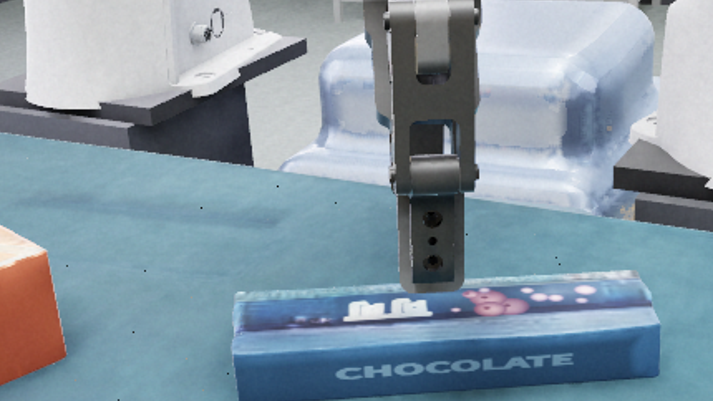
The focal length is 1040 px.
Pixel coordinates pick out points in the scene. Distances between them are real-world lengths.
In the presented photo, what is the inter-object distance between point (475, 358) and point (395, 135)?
0.380 ft

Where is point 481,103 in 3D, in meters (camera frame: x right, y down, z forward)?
(0.087, -0.068, 0.726)

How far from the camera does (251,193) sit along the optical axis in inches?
23.42

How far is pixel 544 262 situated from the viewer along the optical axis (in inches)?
19.22

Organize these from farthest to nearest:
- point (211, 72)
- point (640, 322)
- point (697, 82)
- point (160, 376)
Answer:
point (211, 72) → point (697, 82) → point (160, 376) → point (640, 322)

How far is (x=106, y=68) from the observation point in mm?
747

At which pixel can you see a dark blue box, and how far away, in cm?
(276, 337), 39.4 cm

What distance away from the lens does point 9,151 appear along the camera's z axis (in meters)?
0.69

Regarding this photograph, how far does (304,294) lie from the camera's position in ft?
1.40

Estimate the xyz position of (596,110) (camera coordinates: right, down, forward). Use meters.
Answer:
(0.164, -0.062, 0.713)

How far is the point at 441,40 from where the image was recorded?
0.977 ft

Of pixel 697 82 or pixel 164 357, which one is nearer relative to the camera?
pixel 164 357

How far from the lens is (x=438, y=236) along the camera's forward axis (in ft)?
1.11

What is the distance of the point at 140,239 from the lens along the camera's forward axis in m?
0.55

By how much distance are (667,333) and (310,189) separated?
9.32 inches

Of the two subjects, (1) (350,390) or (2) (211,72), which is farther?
(2) (211,72)

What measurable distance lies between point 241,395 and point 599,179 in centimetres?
39.2

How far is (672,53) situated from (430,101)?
308 mm
